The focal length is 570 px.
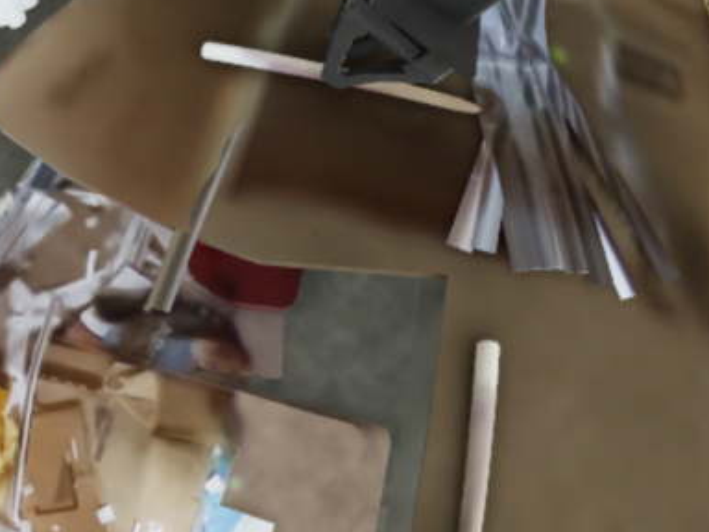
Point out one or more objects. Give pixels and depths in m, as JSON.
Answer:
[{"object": "thin candle", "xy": [468, 527], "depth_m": 0.245}, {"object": "thin flat strip", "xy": [514, 8], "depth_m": 0.408}]

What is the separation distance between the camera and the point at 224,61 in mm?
359

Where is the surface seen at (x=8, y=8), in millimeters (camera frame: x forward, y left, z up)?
(269, 204, 153)

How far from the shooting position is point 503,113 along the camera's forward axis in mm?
359

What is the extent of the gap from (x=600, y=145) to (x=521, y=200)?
0.082 metres

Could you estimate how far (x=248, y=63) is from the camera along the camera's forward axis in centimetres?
35.6

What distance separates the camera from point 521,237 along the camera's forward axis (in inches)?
12.58

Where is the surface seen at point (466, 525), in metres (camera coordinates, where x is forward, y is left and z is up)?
(0.245, -0.053, -0.122)

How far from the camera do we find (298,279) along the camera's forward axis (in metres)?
0.615

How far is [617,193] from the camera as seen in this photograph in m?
0.337

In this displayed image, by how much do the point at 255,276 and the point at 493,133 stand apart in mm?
341

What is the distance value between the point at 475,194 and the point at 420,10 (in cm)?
11.8

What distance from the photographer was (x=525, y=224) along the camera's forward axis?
32.2cm

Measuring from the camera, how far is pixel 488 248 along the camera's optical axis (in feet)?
1.038

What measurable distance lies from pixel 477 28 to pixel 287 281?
38.5 cm
